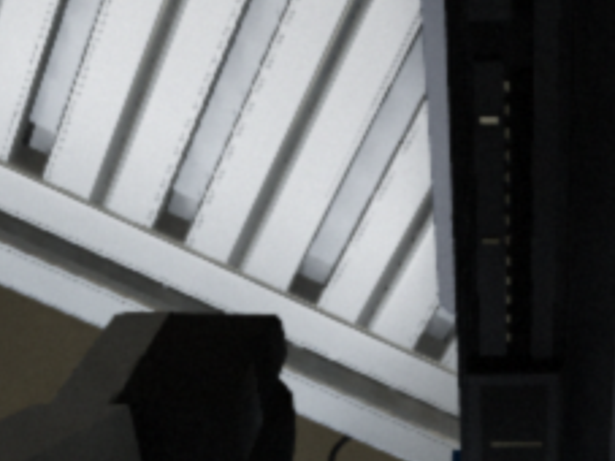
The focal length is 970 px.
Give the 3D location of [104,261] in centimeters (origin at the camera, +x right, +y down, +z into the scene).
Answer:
(-5.8, 1.0, 30.5)

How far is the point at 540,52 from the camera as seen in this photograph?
7.8 cm

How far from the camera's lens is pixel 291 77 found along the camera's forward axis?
257 mm

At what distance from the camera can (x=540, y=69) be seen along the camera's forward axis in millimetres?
79

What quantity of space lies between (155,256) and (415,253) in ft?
0.240

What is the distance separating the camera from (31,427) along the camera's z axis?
77 millimetres

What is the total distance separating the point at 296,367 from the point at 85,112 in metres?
0.092

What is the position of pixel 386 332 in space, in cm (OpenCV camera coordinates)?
(2.3, 3.0, 28.4)

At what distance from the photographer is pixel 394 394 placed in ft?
1.006

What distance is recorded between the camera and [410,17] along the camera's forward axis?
24.4 centimetres

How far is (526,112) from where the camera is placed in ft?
0.268

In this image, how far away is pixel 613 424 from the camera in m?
0.097
